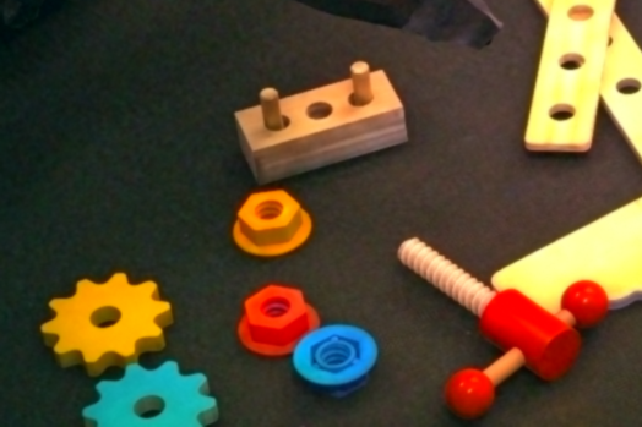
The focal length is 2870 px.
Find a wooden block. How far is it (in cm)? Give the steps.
Location: (265, 138)
Opposite edges: (240, 143), (398, 97)
Size in the image = √((398 − 240)² + (143 − 97)²) = 165 px
True size ≈ 7.3 cm
Depth = focal length × true size / size in the image = 2870 × 7.3 / 165 = 127.0 cm
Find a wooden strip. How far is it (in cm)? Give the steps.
Location: (585, 91)
Opposite edges: (544, 40), (606, 51)
Size in the image = √((606 − 544)² + (51 − 40)²) = 63 px
True size ≈ 3.0 cm
Depth = focal length × true size / size in the image = 2870 × 3.0 / 63 = 136.7 cm
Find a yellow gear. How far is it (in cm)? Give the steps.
Location: (69, 333)
Opposite edges: (44, 340), (170, 307)
Size in the image = √((170 − 44)² + (340 − 307)²) = 130 px
True size ≈ 5.5 cm
Depth = focal length × true size / size in the image = 2870 × 5.5 / 130 = 121.4 cm
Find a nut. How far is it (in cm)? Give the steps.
Location: (260, 230)
Opposite edges: (247, 252), (293, 200)
Size in the image = √((293 − 247)² + (252 − 200)²) = 69 px
True size ≈ 3.1 cm
Depth = focal length × true size / size in the image = 2870 × 3.1 / 69 = 128.9 cm
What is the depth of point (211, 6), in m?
1.388
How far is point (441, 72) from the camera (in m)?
1.333
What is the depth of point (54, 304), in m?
1.220
